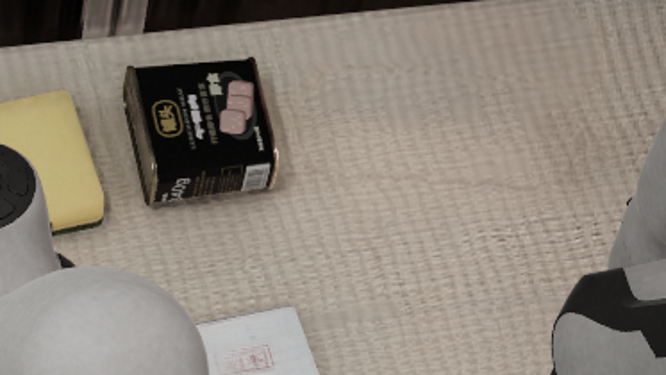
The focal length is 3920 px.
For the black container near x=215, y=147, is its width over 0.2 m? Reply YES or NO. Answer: NO
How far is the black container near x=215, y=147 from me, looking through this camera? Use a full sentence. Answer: The distance between the lens and the black container near x=215, y=147 is 2.67 m.
